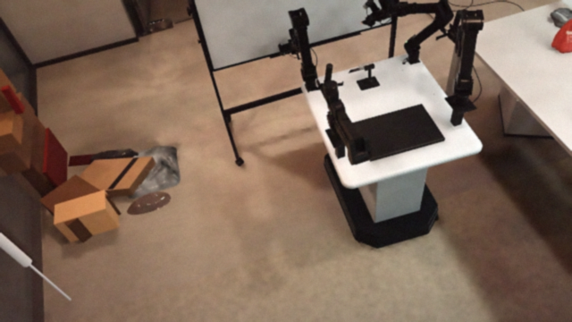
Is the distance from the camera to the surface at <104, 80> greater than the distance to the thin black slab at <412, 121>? Yep.
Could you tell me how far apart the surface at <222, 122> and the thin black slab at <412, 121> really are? approx 165 cm
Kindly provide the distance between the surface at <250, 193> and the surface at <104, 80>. It comes to 188 cm.
